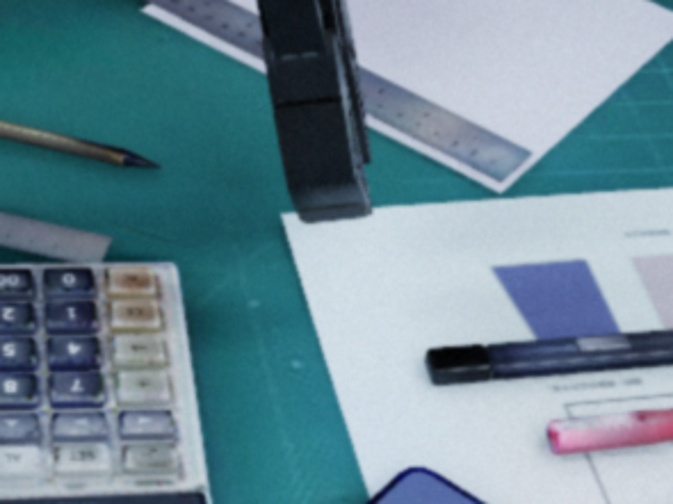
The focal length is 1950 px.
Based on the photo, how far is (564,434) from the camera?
0.722 meters

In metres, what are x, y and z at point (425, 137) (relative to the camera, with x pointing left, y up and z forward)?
(-0.039, 0.051, 0.866)

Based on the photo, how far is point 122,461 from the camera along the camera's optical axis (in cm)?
67.5

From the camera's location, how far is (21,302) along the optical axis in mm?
736

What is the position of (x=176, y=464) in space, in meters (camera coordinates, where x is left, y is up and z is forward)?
(0.055, -0.073, 0.672)

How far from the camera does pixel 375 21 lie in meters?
0.936

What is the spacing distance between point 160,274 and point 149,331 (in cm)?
3.8

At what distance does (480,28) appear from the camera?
3.090 ft

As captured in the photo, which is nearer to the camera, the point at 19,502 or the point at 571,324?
the point at 19,502

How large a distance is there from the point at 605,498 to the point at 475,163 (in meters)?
0.194

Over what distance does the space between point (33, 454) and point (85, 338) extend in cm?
6.6

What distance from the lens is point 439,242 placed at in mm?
813

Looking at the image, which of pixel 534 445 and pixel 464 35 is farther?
pixel 464 35

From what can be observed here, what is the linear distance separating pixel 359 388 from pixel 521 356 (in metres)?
0.065

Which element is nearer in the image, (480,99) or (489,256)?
(489,256)

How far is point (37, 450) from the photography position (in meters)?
0.671

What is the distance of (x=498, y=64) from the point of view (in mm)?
920

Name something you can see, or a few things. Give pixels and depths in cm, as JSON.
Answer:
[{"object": "short steel ruler", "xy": [10, 224], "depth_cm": 79.4}, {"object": "white paper sheet", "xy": [546, 71], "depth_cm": 92.0}, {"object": "black utility knife", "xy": [660, 350], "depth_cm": 76.8}, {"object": "pencil", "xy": [10, 131], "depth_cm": 83.4}]
